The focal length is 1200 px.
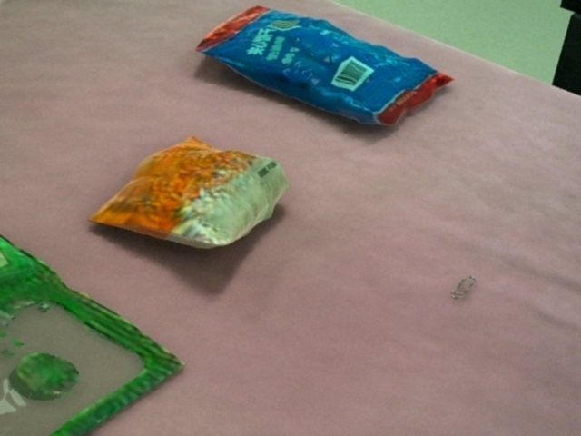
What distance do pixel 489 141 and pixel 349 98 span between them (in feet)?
0.372

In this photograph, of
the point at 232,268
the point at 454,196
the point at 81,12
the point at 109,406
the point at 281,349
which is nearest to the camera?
the point at 109,406

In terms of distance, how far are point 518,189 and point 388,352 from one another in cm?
21.7

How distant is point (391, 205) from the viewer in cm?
82.5

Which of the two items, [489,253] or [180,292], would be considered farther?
[489,253]

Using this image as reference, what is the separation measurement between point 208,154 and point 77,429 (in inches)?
9.10

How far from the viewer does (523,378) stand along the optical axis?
696mm

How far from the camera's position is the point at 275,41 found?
947 mm

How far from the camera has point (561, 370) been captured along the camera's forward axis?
27.79 inches

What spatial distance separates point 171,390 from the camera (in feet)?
2.145

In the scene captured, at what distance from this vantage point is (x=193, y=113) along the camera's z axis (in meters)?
0.893

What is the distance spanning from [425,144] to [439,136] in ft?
0.062

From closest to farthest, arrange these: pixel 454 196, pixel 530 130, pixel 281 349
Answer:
pixel 281 349 < pixel 454 196 < pixel 530 130

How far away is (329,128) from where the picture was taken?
89.9 centimetres

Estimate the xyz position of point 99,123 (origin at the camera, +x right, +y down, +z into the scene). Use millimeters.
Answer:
(-138, -68, 866)

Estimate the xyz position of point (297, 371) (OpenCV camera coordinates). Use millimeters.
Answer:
(4, 87, 678)

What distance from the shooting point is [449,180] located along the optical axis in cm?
86.0

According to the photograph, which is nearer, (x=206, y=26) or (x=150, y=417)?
(x=150, y=417)

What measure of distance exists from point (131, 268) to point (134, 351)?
7.8 centimetres

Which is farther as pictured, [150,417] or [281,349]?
[281,349]

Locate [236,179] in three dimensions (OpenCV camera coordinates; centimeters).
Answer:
(-3.4, -2.5, 76.6)

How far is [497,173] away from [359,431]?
296 mm

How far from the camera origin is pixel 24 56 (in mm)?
933
